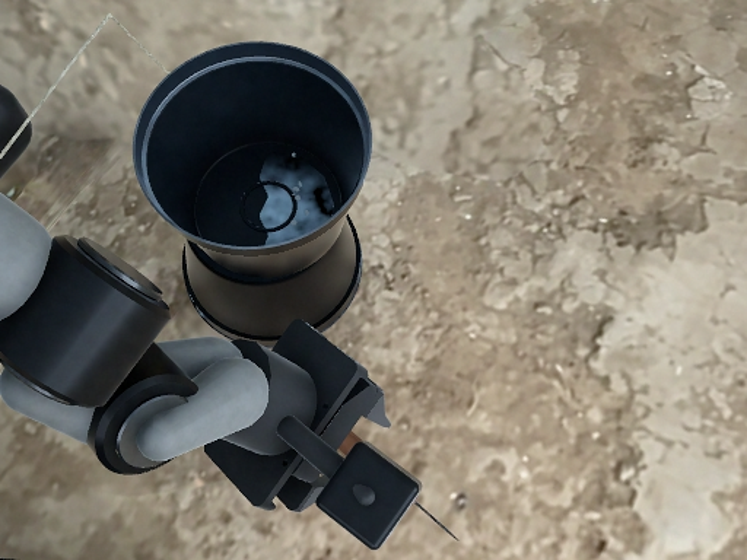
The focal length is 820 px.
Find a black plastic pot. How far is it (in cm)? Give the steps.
Pixel: (228, 171)
Endpoints: (147, 99), (352, 202)
Apparent span = √((352 − 147)² + (202 − 99)²) = 229 px
True span ≈ 15.4 cm
Distance = focal length × true span / apparent span = 820 × 15.4 / 229 = 55.1 cm
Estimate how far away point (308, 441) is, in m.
0.448
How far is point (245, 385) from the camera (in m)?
0.431
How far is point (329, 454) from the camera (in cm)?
44.2
